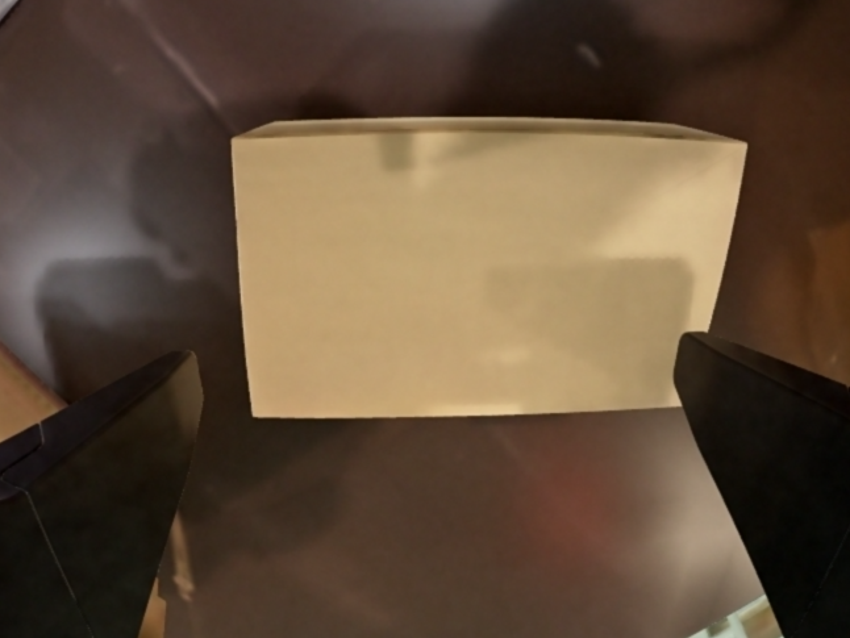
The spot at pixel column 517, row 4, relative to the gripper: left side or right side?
right
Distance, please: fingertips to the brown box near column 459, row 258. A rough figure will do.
~6 centimeters
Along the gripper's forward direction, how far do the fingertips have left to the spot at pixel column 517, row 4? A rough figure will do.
~10 centimeters
